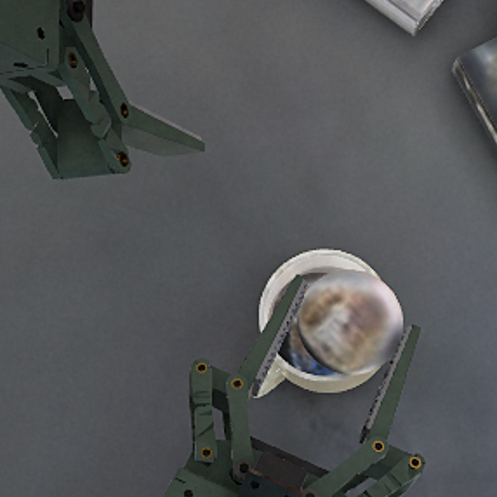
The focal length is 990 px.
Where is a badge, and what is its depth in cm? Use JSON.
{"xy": [348, 310], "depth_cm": 55.5}
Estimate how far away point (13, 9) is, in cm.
33.0
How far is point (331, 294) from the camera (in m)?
0.556
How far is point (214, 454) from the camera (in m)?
0.485
